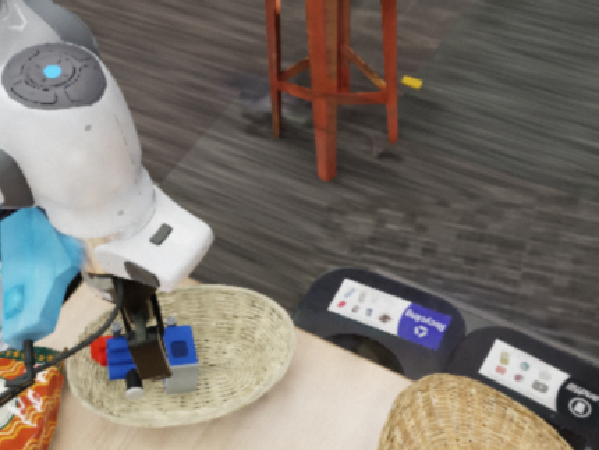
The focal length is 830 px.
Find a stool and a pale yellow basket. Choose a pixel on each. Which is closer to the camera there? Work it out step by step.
Stool: at (326, 18), depth: about 200.7 cm
Pale yellow basket: at (94, 400), depth: about 83.0 cm
Depths: 83.0 < 200.7
Closer: pale yellow basket
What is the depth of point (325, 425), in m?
0.831
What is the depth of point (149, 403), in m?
0.856
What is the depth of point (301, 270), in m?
2.216
